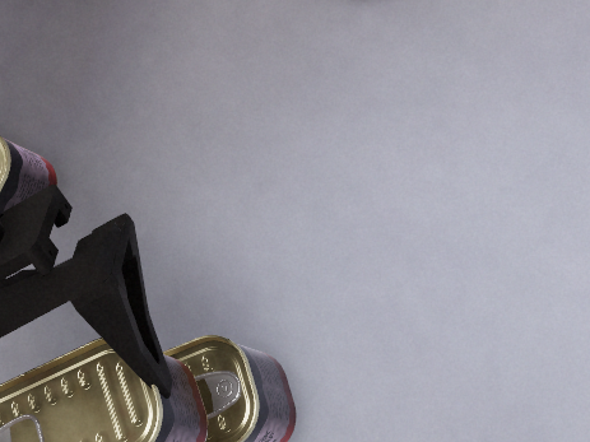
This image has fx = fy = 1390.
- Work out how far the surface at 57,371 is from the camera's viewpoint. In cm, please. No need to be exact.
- 63 centimeters, roughly.
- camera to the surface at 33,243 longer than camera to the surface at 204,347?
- No
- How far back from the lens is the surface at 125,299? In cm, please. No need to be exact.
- The camera is 58 centimeters from the surface at 125,299.
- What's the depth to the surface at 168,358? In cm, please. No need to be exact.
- Its depth is about 65 centimeters.
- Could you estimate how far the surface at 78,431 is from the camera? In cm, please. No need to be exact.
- Around 62 centimeters.
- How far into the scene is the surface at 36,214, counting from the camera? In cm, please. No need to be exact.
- It's 59 centimeters away.
